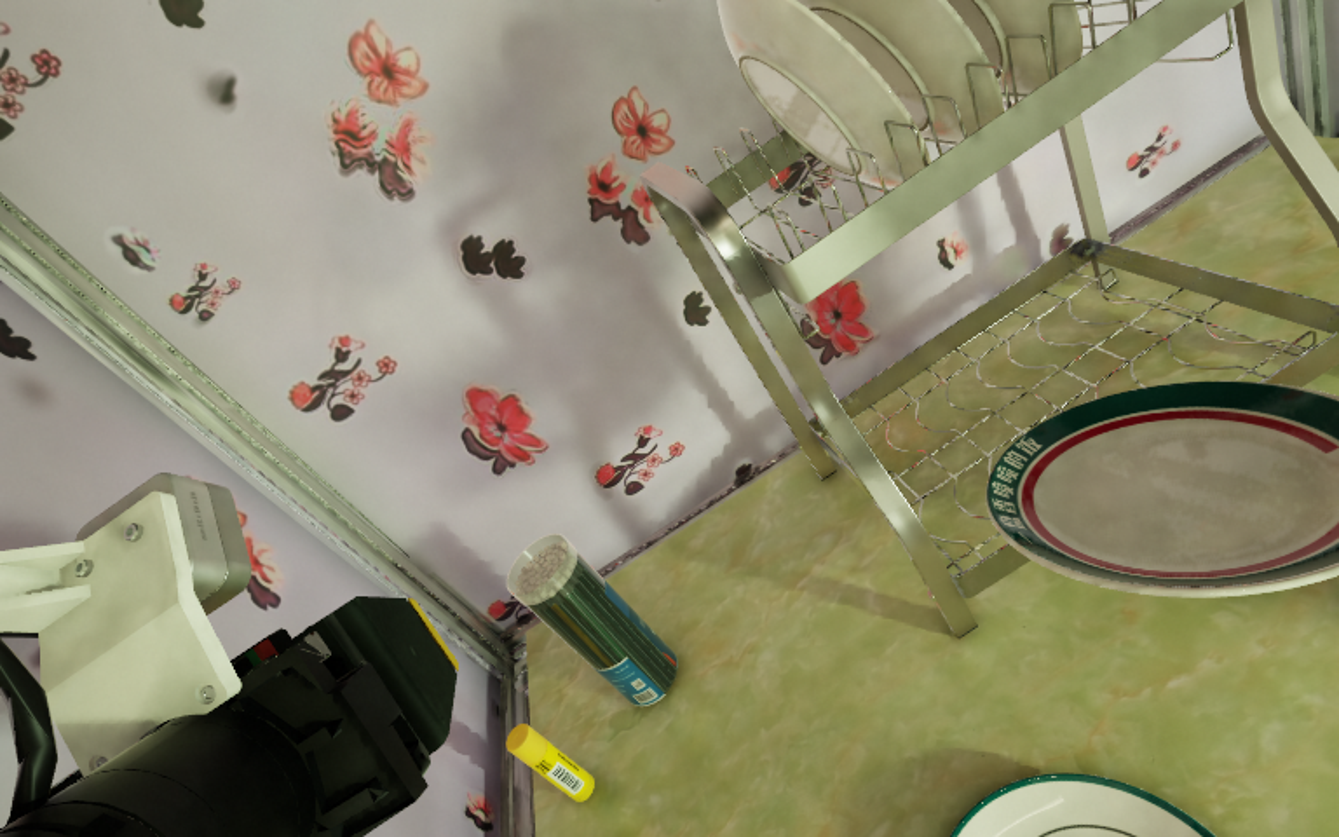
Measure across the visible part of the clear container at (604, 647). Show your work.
Physical size ~ 6.5 cm
Opposite edges: (585, 660), (634, 611)
Size in the image = sqrt((634 - 585)**2 + (660 - 611)**2) = 69 px
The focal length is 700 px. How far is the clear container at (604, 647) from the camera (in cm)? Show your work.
Distance = focal length * physical size / size in the image = 700 * 6.5 / 69 = 65.9 cm
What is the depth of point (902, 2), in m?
0.413
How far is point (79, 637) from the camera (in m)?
0.205
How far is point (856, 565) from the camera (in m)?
0.691
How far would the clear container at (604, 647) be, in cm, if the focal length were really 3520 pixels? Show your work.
Distance = focal length * physical size / size in the image = 3520 * 6.5 / 69 = 331.6 cm
